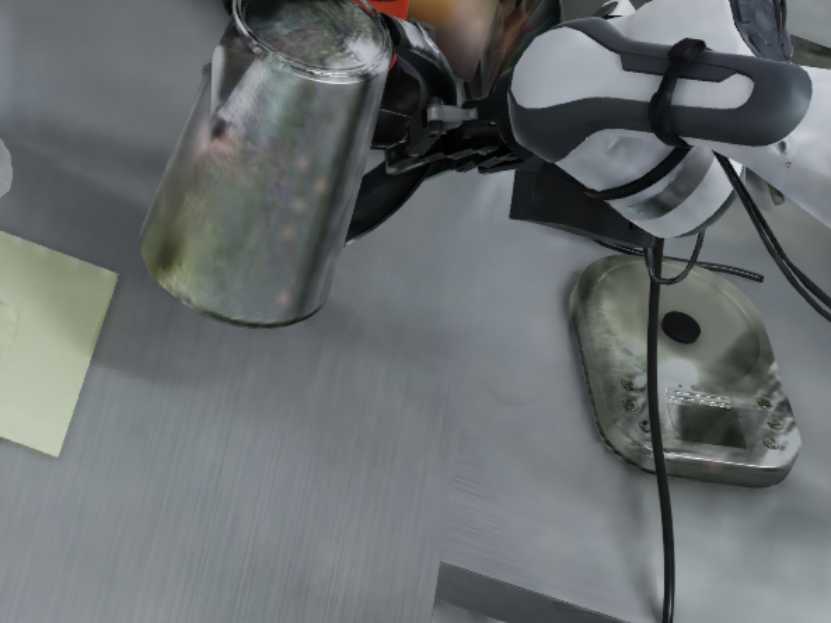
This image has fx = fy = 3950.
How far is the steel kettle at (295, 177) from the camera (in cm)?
286.0
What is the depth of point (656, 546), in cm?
299.1
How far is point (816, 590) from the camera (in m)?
3.018
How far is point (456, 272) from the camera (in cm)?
315.3
